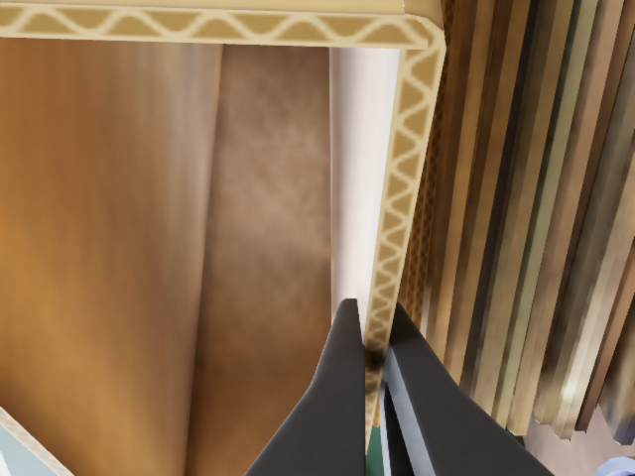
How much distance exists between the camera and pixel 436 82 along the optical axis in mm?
70

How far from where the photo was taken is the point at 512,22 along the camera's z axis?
0.233 metres

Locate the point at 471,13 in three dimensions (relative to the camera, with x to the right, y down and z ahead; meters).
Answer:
(0.048, -0.071, 0.239)

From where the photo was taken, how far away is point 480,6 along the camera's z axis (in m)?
0.236

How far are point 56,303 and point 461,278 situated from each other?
169 mm

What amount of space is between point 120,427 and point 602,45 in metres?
0.200

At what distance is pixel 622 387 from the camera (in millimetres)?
357

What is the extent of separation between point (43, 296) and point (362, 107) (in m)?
0.089

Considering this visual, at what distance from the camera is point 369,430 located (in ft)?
0.520

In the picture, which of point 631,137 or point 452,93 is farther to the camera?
point 631,137

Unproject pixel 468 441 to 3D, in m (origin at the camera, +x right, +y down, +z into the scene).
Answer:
(0.019, 0.025, 0.095)

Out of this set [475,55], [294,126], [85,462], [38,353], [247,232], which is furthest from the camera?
[294,126]

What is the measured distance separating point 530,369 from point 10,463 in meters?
0.397

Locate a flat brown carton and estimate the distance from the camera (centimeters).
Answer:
[461, 108], 25.7 centimeters

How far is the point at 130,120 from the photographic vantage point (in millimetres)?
247

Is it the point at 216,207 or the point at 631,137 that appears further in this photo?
the point at 216,207

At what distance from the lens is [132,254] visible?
0.250 m

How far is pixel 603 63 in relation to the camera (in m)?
0.258
